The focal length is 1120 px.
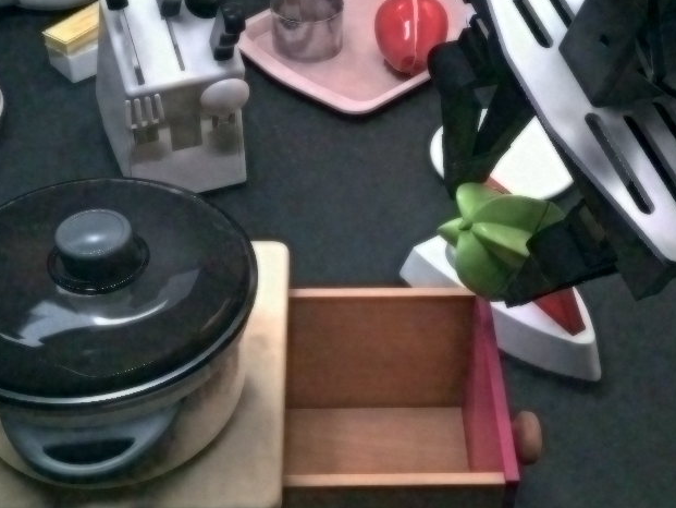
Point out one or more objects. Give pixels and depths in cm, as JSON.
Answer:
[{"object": "white pot", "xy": [101, 450], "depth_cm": 38.5}, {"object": "green toy star fruit", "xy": [492, 256], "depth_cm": 46.0}, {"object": "metal ring", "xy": [307, 33], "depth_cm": 81.7}, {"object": "dark pot lid", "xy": [171, 255], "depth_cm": 41.4}]

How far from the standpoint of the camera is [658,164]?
381 mm

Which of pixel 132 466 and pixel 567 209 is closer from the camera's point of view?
pixel 132 466

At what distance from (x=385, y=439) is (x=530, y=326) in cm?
10.6

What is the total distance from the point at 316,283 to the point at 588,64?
12.53 inches

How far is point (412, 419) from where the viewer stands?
1.872 ft

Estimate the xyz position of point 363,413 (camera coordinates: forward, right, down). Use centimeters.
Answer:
(57.3, 1.3, 8.1)

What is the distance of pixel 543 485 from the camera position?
56.0cm

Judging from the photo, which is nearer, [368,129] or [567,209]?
[567,209]

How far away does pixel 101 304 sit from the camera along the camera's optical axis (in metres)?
0.396

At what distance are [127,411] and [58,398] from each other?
2.4 cm

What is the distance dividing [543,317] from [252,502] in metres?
0.244

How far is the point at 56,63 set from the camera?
82.8cm

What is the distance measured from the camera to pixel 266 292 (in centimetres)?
50.2

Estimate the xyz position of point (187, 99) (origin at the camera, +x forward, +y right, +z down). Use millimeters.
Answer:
(658, -88, -90)

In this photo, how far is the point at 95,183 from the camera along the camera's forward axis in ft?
1.474

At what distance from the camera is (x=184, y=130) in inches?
27.52

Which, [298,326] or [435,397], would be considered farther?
[435,397]
